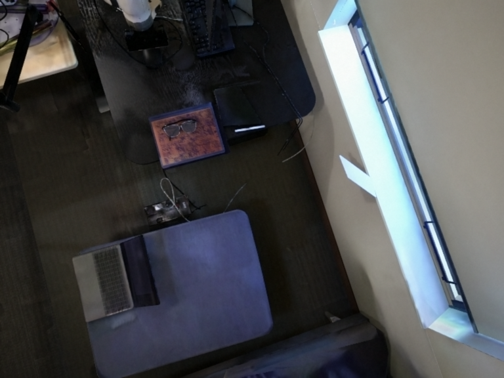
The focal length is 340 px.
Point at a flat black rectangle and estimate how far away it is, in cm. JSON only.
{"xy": [231, 100], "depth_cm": 133.9}
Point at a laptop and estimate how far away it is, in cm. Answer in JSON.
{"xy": [117, 276], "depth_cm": 148.7}
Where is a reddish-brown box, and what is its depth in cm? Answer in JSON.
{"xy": [170, 150], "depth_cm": 124.9}
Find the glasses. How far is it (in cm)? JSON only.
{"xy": [170, 128], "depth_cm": 124.0}
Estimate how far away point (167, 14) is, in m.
1.367
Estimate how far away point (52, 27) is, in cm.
127.3
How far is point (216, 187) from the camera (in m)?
2.028
